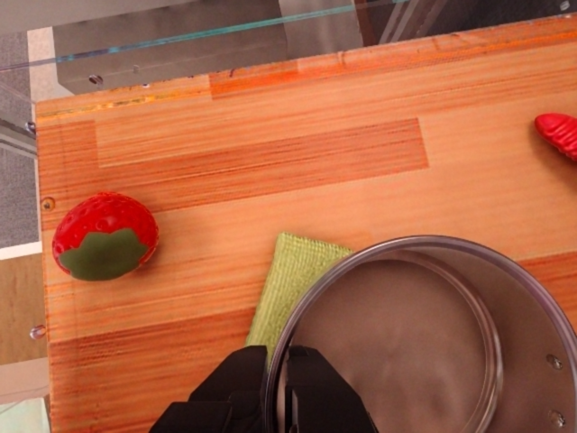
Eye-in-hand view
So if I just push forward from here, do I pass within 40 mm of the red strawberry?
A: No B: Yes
A
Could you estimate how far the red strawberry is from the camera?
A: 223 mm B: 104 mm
B
